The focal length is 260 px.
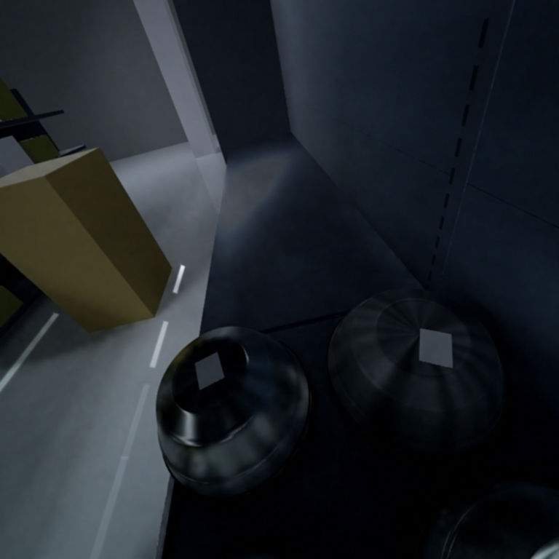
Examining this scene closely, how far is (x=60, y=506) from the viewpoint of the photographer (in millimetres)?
1039

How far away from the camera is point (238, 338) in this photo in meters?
0.242

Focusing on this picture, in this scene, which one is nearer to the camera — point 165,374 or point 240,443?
point 240,443

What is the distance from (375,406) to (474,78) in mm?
266

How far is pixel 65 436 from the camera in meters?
1.267

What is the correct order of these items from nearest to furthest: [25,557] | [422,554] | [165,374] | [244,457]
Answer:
[422,554], [244,457], [165,374], [25,557]

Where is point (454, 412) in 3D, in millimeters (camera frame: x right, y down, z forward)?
(124, 94, 181)

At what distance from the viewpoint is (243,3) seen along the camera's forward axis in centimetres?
99.9

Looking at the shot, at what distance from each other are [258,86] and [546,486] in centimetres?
145.1

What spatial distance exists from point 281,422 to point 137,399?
4.759 feet

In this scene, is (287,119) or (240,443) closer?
(240,443)

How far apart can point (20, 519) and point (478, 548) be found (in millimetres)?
1686

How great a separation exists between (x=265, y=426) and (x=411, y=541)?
12.2 centimetres

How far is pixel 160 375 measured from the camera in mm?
1427

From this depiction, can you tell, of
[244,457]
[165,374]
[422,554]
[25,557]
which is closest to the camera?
[422,554]

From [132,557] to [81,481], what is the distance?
0.417 meters

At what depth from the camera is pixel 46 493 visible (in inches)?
42.88

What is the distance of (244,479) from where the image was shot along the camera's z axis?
0.198 metres

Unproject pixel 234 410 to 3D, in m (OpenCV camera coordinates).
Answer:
(-0.035, 0.101, 0.197)

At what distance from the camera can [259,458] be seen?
0.658 feet

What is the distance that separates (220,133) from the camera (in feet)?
4.150

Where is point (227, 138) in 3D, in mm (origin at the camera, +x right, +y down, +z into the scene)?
(-261, -706, 1282)

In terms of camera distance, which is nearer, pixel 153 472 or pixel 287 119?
pixel 153 472
